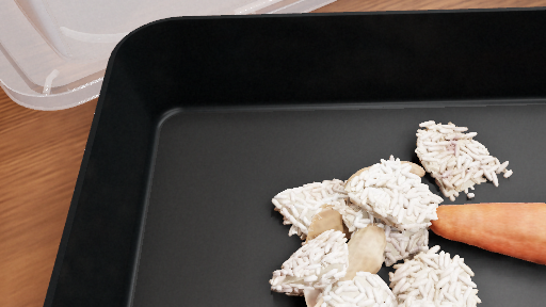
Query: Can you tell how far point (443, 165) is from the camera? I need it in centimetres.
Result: 23.2
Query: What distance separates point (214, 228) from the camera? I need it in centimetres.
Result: 22.4
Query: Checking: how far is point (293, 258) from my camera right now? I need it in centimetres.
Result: 20.6
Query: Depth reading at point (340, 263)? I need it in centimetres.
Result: 18.7
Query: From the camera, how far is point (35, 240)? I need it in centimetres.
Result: 22.7
